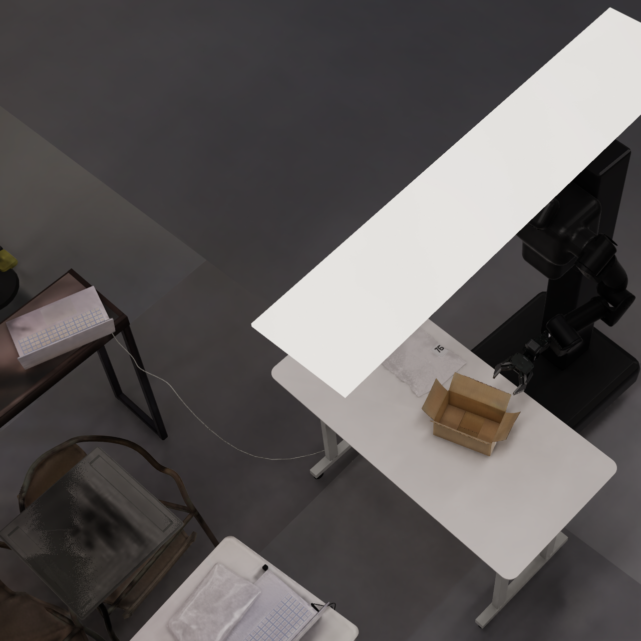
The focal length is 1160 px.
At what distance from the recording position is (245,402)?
5257 mm

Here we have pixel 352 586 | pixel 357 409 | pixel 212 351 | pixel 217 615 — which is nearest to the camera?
pixel 217 615

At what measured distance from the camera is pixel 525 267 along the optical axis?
5593mm

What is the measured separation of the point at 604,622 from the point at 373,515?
102.4 centimetres

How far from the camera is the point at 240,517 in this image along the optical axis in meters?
4.931

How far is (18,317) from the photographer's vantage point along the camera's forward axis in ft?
14.539

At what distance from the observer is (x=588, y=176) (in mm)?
3978

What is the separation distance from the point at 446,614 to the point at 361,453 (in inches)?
35.55

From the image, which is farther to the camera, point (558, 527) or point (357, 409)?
point (357, 409)

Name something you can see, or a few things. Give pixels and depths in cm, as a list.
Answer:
- laptop (39, 335): 437.6 cm
- brown cardboard box (469, 400): 417.2 cm

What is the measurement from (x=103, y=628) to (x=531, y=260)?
225.3 cm

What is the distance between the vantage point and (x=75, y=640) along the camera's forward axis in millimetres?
4216

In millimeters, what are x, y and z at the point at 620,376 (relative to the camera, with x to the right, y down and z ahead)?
(1279, 238, 4930)

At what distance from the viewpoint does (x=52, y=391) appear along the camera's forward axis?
5356mm

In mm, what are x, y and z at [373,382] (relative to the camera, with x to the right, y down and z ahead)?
(200, 234, 4342)

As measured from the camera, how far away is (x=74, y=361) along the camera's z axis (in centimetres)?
433.7

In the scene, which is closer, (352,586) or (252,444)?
(352,586)

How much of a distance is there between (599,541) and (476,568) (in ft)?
1.708
